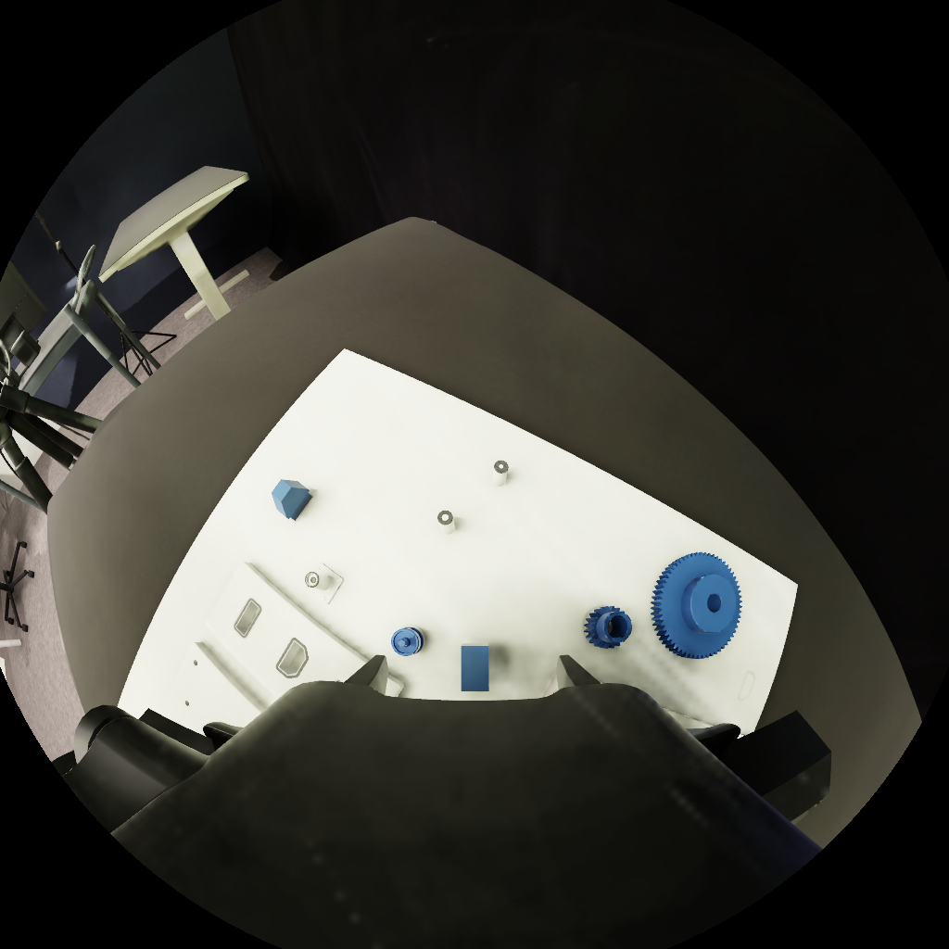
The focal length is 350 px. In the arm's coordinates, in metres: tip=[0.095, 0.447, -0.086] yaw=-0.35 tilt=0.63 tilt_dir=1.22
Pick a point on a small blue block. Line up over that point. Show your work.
Small blue block: pixel (288, 502)
Spot straight below the gripper: (472, 664)
Offset right in the image ≈ -0.102 m
Offset up in the image ≈ 0.076 m
Image right, in the arm's axes = (cos(yaw), sin(yaw)) = (cos(-0.35), sin(-0.35)) = (0.939, -0.343)
Image up, in the arm's axes = (-sin(yaw), cos(yaw)) = (0.343, 0.939)
Move = offset right × image right + offset up × image up = -0.102 × (0.939, -0.343) + 0.076 × (0.343, 0.939) = (-0.070, 0.106) m
Target = tip + move = (0.095, 0.447) + (-0.070, 0.106) = (0.025, 0.553) m
Distance to move = √((-0.070)² + 0.106²) = 0.127 m
Lined up before moving (within 0.02 m)? 0.127 ≥ 0.02, so no
